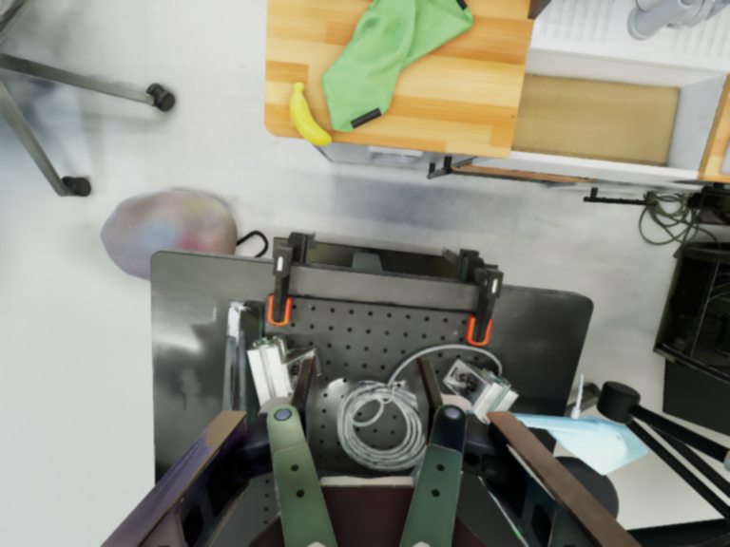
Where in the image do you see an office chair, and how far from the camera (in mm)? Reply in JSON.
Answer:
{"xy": [24, 67], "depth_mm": 917}

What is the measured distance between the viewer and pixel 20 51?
3.365 feet

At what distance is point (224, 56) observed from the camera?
103.1 centimetres

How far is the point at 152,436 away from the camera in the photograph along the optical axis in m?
1.320

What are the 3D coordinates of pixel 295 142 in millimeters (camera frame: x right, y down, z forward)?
(-221, -414, 1087)

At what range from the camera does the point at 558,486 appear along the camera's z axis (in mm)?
101

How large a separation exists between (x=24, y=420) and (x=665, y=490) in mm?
2530

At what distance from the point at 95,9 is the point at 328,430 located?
4.395 feet

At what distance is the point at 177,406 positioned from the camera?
501 mm

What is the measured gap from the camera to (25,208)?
112.7cm

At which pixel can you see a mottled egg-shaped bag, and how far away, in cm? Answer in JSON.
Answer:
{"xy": [159, 223], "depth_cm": 99.2}

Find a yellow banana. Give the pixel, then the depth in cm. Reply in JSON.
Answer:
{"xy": [314, 130], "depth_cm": 51.5}

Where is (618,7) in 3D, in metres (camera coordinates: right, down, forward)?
(0.376, -0.395, 0.509)

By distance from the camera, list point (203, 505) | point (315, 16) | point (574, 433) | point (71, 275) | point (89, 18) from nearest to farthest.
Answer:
point (203, 505), point (574, 433), point (315, 16), point (89, 18), point (71, 275)

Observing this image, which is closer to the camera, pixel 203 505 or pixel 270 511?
pixel 203 505

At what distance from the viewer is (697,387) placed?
1.272m

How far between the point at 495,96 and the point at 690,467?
172.5cm

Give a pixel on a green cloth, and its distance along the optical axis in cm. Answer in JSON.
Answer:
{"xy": [376, 44], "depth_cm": 49.6}

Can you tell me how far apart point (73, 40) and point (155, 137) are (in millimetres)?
340

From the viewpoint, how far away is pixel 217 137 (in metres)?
1.082

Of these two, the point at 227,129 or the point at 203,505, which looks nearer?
the point at 203,505
